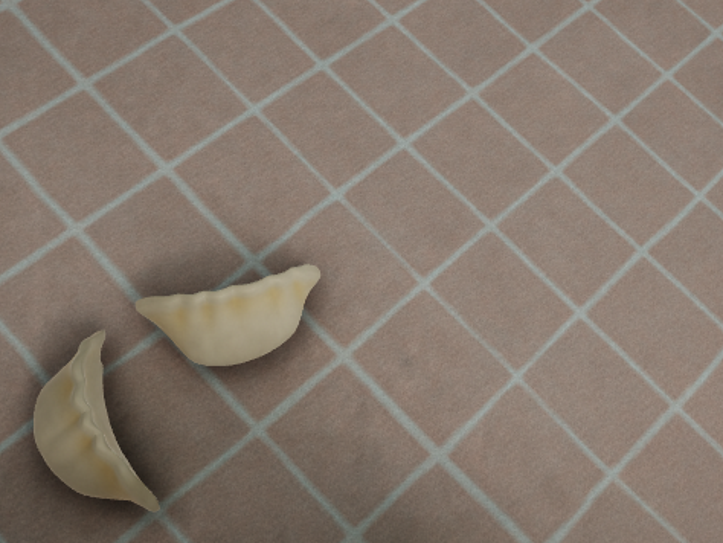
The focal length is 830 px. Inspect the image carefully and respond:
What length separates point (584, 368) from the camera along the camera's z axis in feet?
0.976

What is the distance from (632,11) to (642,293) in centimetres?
14.0

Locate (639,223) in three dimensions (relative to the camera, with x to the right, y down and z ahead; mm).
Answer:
(111, -19, 326)

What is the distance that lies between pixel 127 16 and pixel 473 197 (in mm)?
154

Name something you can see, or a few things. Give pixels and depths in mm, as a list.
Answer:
- white dumpling [220,328]: 265 mm

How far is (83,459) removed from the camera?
24.3 centimetres

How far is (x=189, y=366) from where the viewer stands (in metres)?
0.281

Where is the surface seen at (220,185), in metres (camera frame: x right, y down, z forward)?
(-0.052, -0.032, 0.309)

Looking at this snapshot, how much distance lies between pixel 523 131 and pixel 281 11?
11.1 centimetres

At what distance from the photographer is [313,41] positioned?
13.48 inches

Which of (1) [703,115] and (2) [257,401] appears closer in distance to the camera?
(2) [257,401]

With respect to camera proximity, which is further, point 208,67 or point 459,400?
point 208,67

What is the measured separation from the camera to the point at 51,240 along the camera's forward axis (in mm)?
294

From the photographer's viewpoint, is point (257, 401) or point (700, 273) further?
point (700, 273)

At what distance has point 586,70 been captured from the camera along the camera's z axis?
0.355 m

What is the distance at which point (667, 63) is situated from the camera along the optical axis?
0.363 meters

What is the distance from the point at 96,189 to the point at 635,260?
0.203 meters

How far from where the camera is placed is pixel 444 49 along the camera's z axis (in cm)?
35.0
